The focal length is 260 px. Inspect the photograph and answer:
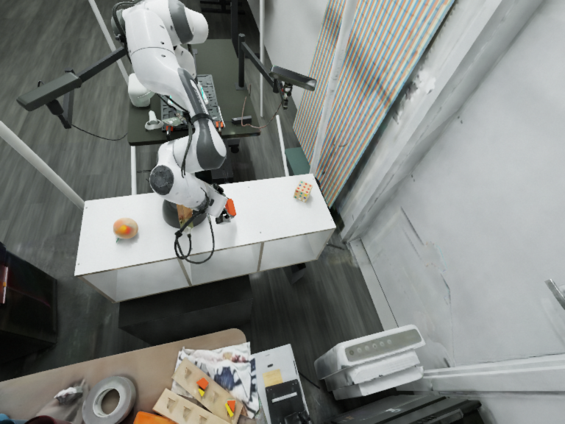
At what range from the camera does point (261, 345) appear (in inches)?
60.92

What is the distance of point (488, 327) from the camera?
107.2 cm

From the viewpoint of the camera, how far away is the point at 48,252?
1.678 meters

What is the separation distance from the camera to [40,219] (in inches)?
70.59

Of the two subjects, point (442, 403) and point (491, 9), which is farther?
point (442, 403)

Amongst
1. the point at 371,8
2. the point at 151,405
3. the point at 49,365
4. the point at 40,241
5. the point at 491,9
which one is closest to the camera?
the point at 151,405

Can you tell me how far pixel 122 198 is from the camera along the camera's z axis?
3.297 ft

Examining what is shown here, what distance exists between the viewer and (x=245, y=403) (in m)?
0.764

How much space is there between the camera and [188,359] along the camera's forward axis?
2.639 ft

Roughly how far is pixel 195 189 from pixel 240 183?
0.442 m

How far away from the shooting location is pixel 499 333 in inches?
40.45

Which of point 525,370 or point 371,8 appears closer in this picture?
point 525,370

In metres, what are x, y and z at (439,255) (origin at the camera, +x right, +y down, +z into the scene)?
(0.757, 0.208, 1.270)

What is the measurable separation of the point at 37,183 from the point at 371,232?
96.77 inches

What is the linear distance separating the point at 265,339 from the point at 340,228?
933mm

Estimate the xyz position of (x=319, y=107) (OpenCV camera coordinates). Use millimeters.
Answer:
(262, -735, 1860)

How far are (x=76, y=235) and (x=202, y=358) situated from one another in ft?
4.949
